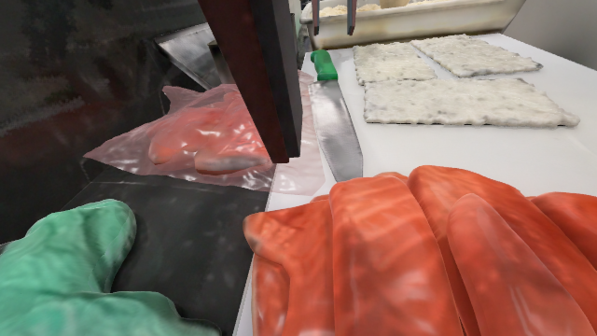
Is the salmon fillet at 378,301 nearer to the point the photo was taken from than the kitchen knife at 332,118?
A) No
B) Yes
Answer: B
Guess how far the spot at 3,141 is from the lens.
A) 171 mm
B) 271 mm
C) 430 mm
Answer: A
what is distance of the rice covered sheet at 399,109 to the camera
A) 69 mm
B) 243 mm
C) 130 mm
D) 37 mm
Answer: B
